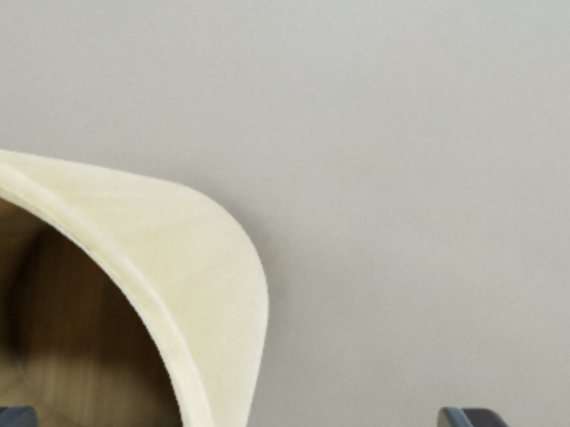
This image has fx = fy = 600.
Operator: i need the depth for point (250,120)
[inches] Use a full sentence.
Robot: Point (250,120) has a depth from the camera of 7.6 inches.
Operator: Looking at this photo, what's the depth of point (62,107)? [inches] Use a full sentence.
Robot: Along the camera's viewing axis, point (62,107) is 7.6 inches out.
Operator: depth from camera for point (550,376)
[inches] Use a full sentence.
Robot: In this image, the depth of point (550,376) is roughly 7.7 inches.
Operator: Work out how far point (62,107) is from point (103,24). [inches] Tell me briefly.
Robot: Straight-line distance, point (62,107) to point (103,24): 1.2 inches.
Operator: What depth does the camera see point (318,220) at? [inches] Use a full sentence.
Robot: Point (318,220) sits 7.7 inches from the camera.
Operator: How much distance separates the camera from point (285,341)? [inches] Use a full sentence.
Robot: From the viewpoint of this photo, point (285,341) is 7.7 inches away.
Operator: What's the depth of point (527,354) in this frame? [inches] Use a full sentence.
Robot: The distance from the camera to point (527,354) is 7.7 inches.
